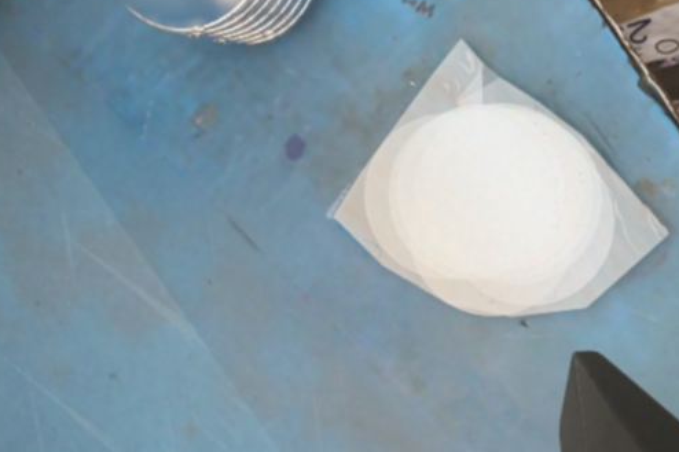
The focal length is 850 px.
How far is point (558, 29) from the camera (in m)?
0.33
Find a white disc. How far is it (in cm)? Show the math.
Location: (454, 206)
Edges: (472, 110), (472, 280)
Size in the image = 280 - 110 = 170 px
Actual size ≈ 6.7 cm
Distance = focal length × actual size / size in the image = 850 × 6.7 / 170 = 33.5 cm
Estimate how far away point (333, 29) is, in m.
0.35
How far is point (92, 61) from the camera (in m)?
0.39
